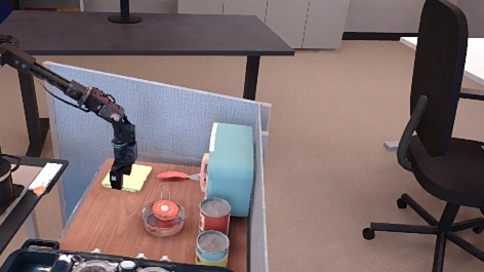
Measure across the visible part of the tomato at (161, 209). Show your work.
True span ≈ 5.8 cm
Opposite edges: (152, 209), (178, 209)
Span in pixels = 178 − 152 = 26 px
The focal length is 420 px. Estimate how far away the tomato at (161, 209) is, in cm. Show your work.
Distance = focal length × true span ÷ span in pixels = 420 × 5.8 ÷ 26 = 93.7 cm
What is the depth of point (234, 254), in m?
0.899
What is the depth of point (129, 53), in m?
2.008
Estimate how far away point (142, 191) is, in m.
1.069
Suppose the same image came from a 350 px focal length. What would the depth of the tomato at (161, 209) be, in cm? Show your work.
Distance = focal length × true span ÷ span in pixels = 350 × 5.8 ÷ 26 = 78.1 cm
